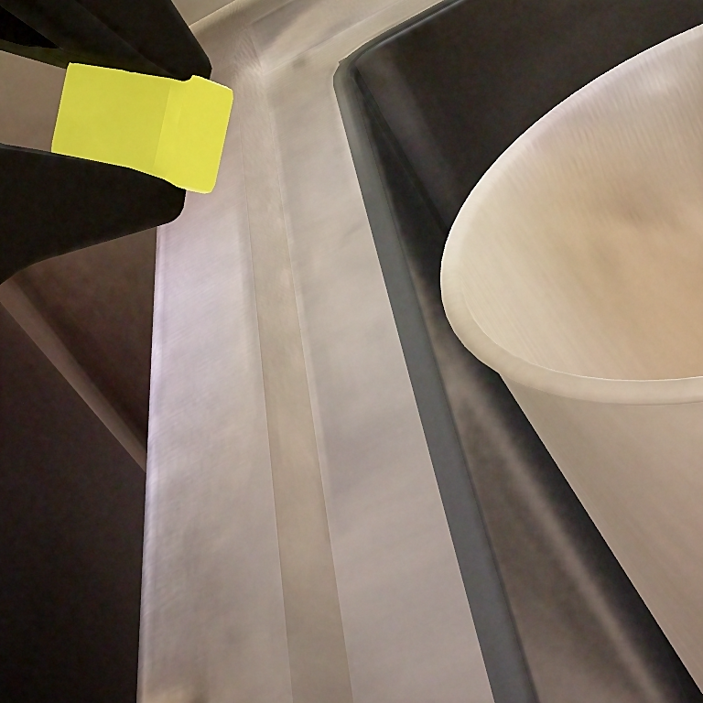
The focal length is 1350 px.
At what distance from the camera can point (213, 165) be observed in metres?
0.123

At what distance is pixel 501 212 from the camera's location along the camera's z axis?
0.387m

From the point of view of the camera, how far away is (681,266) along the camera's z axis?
0.432 metres

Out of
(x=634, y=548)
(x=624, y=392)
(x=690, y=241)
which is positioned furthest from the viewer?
(x=690, y=241)

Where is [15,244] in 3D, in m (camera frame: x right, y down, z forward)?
(-0.022, -0.007, 0.089)

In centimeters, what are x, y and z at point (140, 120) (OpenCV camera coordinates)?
(-1.9, -2.0, 11.8)

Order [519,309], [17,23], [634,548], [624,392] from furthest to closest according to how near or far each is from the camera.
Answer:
[519,309]
[634,548]
[624,392]
[17,23]

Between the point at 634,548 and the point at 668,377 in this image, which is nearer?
the point at 634,548

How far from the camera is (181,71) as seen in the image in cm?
11.5

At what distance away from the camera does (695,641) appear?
36.4 cm

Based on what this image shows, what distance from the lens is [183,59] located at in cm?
11.5

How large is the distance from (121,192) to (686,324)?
35.7 centimetres

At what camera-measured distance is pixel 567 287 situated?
16.09 inches

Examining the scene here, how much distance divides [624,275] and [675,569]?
11.7 centimetres

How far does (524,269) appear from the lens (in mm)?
393

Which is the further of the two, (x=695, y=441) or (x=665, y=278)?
(x=665, y=278)

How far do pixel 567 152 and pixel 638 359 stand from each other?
0.075 meters

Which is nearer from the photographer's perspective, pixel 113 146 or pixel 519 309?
pixel 113 146

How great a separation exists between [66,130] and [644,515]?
23.2 centimetres

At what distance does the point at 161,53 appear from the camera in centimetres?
10.9

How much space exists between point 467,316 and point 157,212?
223mm

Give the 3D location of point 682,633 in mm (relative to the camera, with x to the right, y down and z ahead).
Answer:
(91, 77, 369)

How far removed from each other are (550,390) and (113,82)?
0.635ft
